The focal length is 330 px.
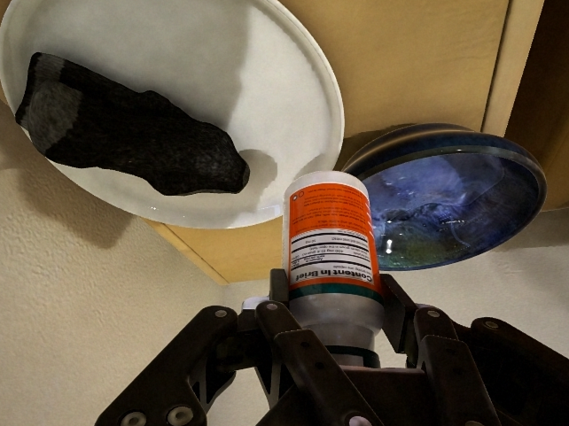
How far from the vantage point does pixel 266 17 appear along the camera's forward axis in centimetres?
21.5

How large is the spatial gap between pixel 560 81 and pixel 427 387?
0.39 metres

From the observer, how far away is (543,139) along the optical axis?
0.38m

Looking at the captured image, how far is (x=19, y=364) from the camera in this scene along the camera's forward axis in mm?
325

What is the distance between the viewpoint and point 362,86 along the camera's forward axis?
262 millimetres

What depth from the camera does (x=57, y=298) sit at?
14.88 inches

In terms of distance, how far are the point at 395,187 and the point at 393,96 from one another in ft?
0.34

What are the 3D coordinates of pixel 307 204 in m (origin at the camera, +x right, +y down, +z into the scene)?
(0.012, -0.004, 0.172)

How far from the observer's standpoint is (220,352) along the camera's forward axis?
0.360 feet

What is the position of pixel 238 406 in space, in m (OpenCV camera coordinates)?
(-0.091, 0.385, 0.630)

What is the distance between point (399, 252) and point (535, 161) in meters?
0.17

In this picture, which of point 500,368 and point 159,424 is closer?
point 159,424

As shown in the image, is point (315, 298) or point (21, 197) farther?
point (21, 197)

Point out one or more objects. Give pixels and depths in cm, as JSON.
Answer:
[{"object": "blue bowl", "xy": [451, 173], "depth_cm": 32.5}]

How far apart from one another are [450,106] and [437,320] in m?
0.22

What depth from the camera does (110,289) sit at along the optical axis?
45.6 centimetres

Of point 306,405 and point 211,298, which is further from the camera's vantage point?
point 211,298

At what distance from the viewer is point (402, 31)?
0.23 metres
